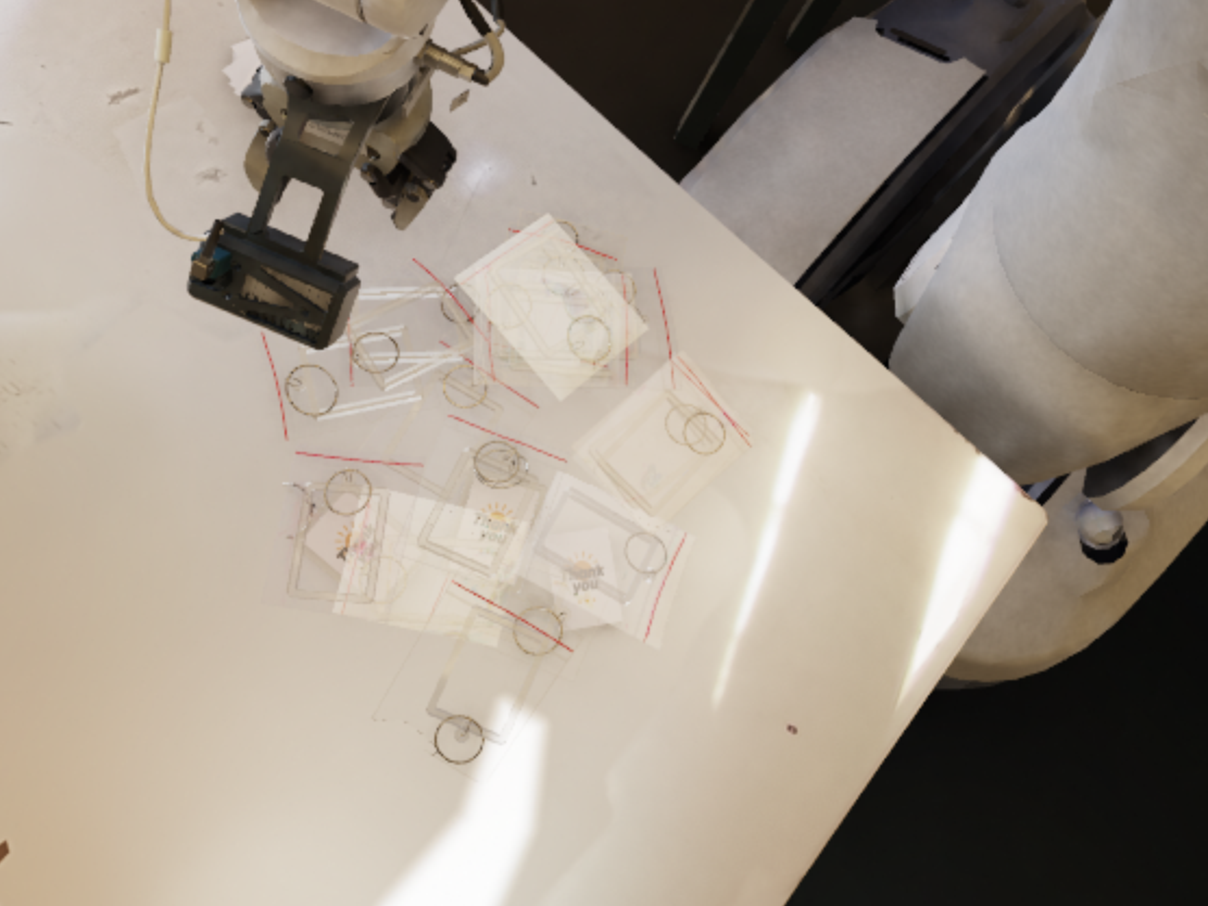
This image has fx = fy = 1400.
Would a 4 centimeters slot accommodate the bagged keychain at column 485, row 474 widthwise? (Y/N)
N
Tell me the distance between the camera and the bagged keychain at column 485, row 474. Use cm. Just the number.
76
